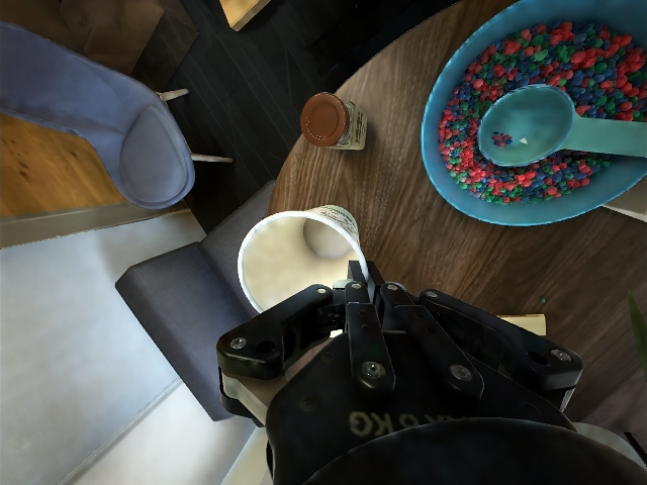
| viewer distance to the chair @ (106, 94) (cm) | 120 |
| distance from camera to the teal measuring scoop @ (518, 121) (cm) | 22 |
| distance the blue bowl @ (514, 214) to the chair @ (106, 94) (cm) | 177 |
